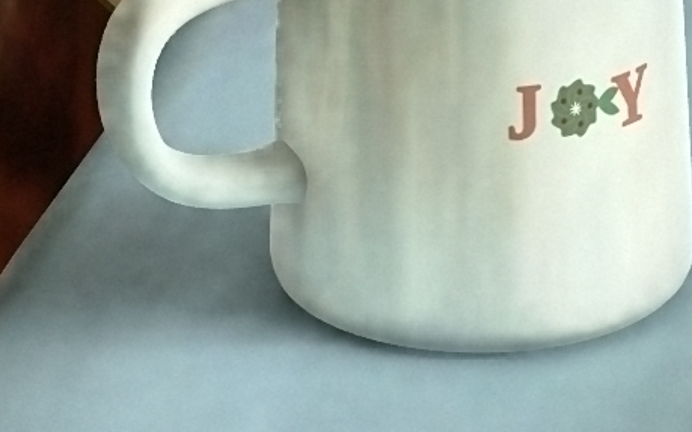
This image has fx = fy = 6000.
**Question:** Can you tell how far pixel (x=88, y=184) is from the camera? Answer in a sentence.
**Answer:** The depth is 145 cm.

**Question:** Can you tell how far pixel (x=32, y=136) is from the camera? Answer in a sentence.
**Answer:** The depth is 241 cm.

**Question:** Can you tell how far pixel (x=235, y=423) is from the camera? Answer in a sentence.
**Answer:** The depth is 131 cm.

**Question:** Can you tell how far pixel (x=630, y=331) is from the camera? Answer in a sentence.
**Answer:** The depth is 135 cm.

**Question:** Can you tell how far pixel (x=125, y=54) is from the camera? Answer in a sentence.
**Answer:** The depth is 132 cm.

